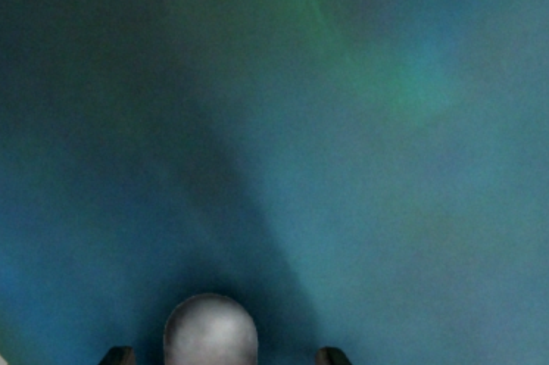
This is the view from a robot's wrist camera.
In your own frame, how far and which ways do you need to move to touch the surface at (x=233, y=21)?
0.1 centimeters right / 7.2 centimeters up / 1.8 centimeters forward.
Distance from the jaw tips to the surface at (x=281, y=152) along the approach axis?
1.4 centimeters.
How far must I translate sideways so my jaws align with the surface at (x=281, y=152)?
1.1 centimeters right.
